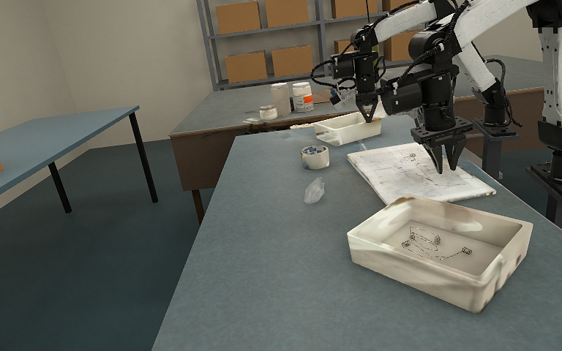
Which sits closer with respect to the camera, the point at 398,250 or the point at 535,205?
the point at 398,250

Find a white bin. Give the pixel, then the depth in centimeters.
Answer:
[330,129], 135.7 centimeters

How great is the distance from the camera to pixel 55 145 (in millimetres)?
1941

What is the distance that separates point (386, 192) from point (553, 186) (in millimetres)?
347

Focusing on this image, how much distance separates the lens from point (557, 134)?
790 millimetres

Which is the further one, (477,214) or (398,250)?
(477,214)

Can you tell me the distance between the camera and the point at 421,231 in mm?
779

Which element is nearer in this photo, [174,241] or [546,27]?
[546,27]

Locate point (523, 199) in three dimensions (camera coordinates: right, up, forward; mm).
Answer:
(1461, -143, 2356)

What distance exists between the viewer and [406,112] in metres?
1.72

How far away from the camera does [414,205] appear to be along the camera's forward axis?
31.67 inches

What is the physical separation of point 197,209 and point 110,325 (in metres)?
0.66

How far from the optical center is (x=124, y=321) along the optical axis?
1.79m

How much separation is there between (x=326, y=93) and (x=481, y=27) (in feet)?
5.12

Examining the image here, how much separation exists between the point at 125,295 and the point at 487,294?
6.008 feet

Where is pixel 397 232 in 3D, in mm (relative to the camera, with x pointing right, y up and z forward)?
(234, -115, 785)

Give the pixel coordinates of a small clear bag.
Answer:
[316, 190]

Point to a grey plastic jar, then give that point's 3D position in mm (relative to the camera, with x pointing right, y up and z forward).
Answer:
(280, 105), at (-2, 336, 1879)

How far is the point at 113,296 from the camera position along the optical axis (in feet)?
6.50

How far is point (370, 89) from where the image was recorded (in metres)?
1.19
